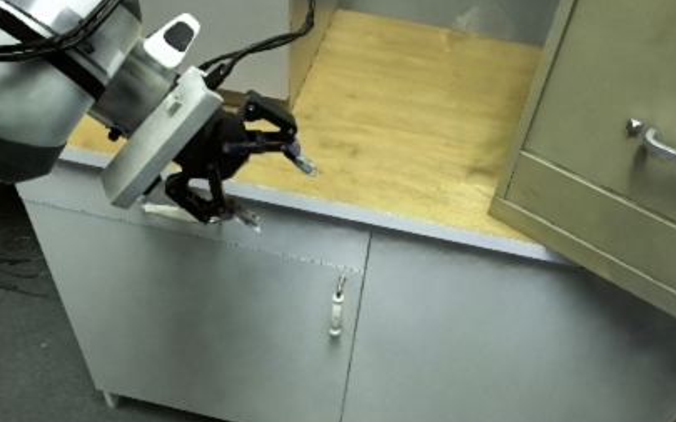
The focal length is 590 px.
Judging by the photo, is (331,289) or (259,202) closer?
(259,202)

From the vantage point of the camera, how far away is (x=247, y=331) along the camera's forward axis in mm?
1158

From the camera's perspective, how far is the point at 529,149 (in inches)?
30.07

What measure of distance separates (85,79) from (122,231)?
0.655m

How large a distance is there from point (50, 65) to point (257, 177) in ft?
1.578

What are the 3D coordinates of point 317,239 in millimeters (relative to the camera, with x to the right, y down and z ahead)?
(-32, 46, 943)

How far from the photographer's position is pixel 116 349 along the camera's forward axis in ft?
4.316

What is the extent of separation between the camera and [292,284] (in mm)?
1033

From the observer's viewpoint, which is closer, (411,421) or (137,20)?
(137,20)

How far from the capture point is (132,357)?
132.4 cm

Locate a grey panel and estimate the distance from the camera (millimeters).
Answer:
(159, 334), 1236 millimeters

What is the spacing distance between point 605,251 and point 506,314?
0.246 metres

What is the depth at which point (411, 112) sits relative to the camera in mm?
1049

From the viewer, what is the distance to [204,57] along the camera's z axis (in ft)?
3.069

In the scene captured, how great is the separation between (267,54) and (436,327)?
538mm

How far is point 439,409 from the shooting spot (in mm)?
1192

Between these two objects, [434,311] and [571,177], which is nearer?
[571,177]

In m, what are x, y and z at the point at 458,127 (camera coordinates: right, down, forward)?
(0.210, -0.146, 1.025)
